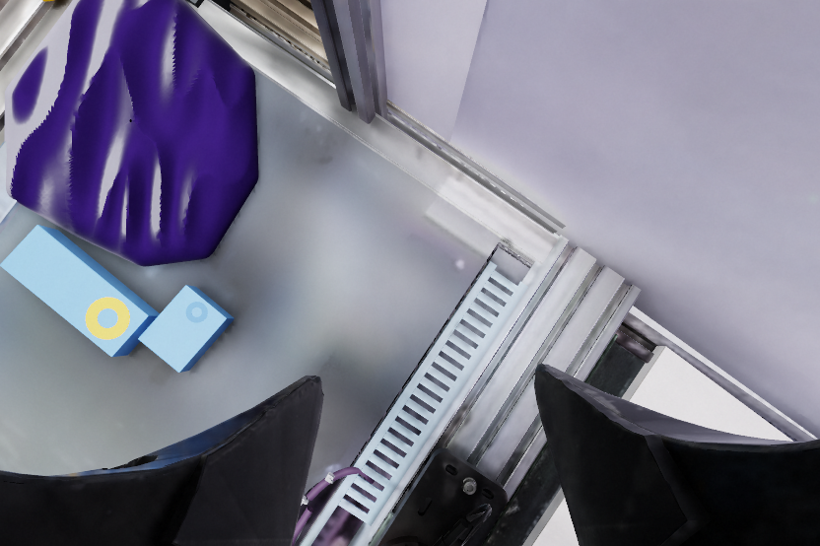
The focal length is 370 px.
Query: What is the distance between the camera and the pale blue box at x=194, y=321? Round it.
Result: ~29 centimeters
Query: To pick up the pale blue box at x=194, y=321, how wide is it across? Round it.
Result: ~6 centimeters
